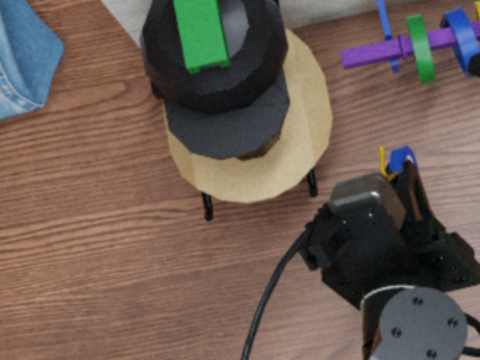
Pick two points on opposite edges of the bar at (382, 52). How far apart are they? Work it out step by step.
Real span ≈ 6.3 cm
Edge pixels: (341, 62), (412, 45)
Apparent span = sqrt((412 - 341)^2 + (62 - 45)^2) = 73 px
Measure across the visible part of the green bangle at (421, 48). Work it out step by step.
Real span ≈ 6.1 cm
Edge pixels: (414, 15), (429, 83)
Apparent span = sqrt((429 - 414)^2 + (83 - 15)^2) = 70 px
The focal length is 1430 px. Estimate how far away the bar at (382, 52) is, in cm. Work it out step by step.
Distance from the camera = focal length * real span / apparent span = 1430 * 6.3 / 73 = 123.4 cm
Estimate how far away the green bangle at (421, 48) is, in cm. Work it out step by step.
Distance from the camera = focal length * real span / apparent span = 1430 * 6.1 / 70 = 124.6 cm
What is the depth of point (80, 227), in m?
1.342
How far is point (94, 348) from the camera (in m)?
1.316
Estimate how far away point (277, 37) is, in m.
1.141
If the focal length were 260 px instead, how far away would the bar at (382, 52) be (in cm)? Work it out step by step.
Distance from the camera = focal length * real span / apparent span = 260 * 6.3 / 73 = 22.4 cm
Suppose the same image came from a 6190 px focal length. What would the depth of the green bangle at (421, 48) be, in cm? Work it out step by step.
Distance from the camera = focal length * real span / apparent span = 6190 * 6.1 / 70 = 539.4 cm
